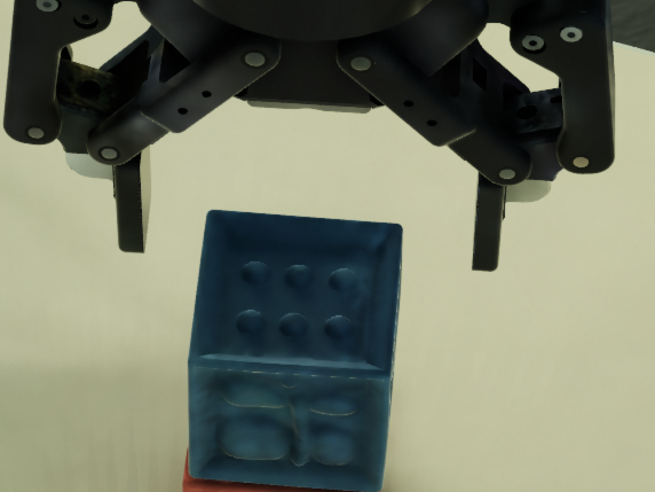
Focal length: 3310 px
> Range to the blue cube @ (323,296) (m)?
0.905 meters.
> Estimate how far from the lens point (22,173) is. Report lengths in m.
1.069 meters.
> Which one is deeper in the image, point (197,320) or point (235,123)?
Point (235,123).
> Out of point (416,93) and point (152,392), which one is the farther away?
Point (152,392).
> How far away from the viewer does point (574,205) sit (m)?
1.067 meters.
